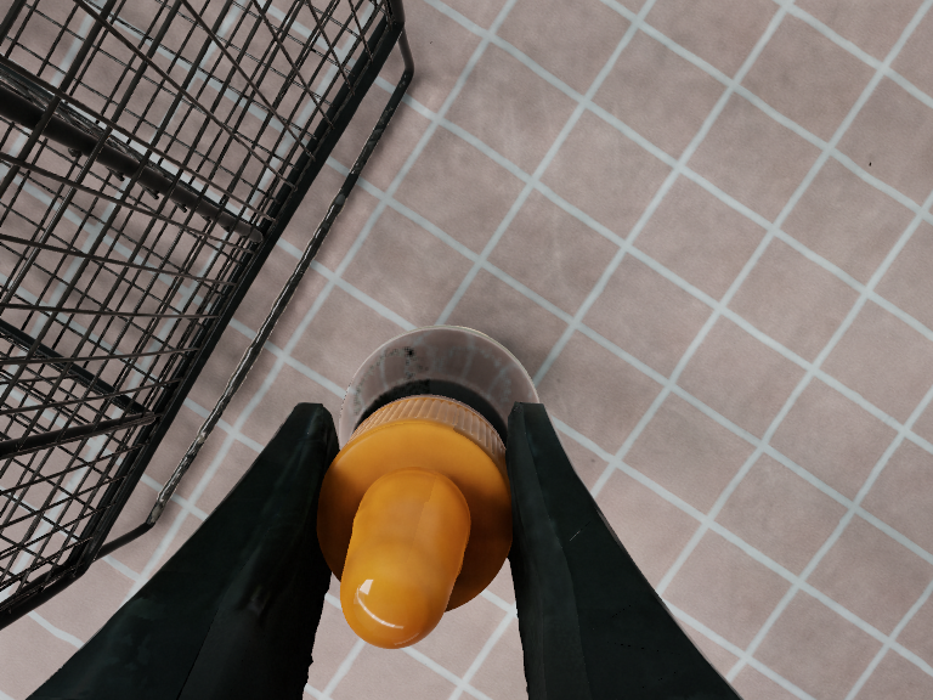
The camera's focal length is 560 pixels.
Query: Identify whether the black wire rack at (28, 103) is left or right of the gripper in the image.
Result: Left.
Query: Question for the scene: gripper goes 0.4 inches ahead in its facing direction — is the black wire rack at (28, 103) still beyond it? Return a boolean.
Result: True
